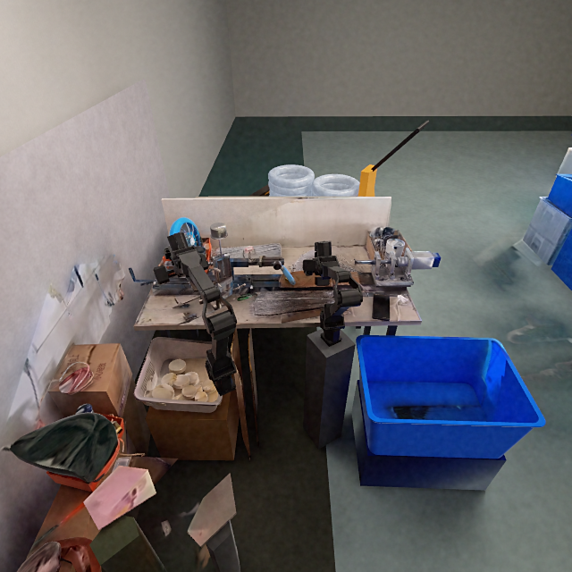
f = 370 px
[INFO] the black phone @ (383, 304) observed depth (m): 1.65
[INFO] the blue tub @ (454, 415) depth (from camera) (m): 1.68
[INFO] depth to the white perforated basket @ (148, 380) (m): 1.60
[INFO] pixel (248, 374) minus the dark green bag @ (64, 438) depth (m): 1.03
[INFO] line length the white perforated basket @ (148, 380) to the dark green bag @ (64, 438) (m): 0.44
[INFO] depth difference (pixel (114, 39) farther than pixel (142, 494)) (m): 1.12
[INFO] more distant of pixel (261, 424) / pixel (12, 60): pixel (261, 424)
